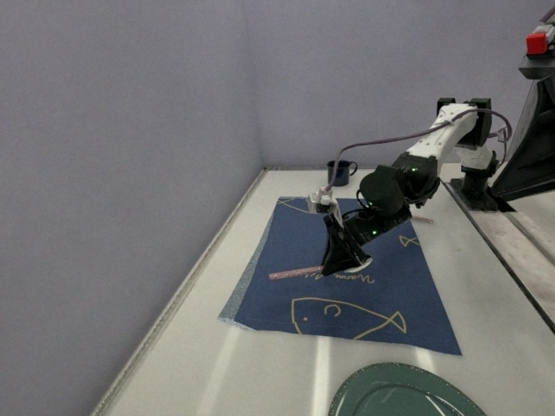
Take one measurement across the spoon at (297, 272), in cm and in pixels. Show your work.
True size: about 11.0 cm
Edge pixels: (269, 277), (322, 269)
Size in pixels = sqrt((322 - 269)^2 + (277 - 269)^2) = 54 px
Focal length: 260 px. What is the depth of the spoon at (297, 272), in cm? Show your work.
Depth = focal length * true size / size in pixels = 260 * 11.0 / 54 = 53.0 cm
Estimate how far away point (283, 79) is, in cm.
110.5
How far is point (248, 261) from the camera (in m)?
0.687
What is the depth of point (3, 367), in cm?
30.5
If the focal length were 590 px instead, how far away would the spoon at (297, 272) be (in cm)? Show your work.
Depth = focal length * true size / size in pixels = 590 * 11.0 / 54 = 120.2 cm
